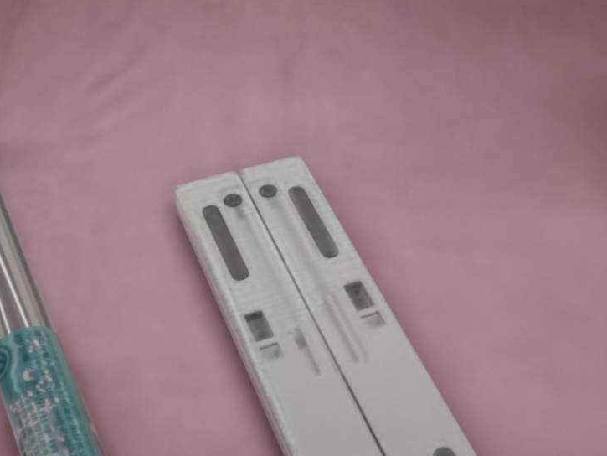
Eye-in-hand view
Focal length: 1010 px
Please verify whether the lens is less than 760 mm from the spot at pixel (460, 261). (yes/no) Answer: yes
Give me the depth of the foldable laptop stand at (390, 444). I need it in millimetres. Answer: approximately 353 mm
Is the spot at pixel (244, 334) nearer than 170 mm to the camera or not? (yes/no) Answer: no
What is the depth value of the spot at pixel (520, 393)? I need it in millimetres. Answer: approximately 386 mm
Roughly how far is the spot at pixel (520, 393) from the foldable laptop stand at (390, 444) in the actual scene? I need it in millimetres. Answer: approximately 64 mm
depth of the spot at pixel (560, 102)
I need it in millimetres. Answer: approximately 511 mm
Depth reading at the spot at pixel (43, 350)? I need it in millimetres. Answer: approximately 366 mm
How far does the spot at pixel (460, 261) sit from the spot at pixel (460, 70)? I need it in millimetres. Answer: approximately 136 mm
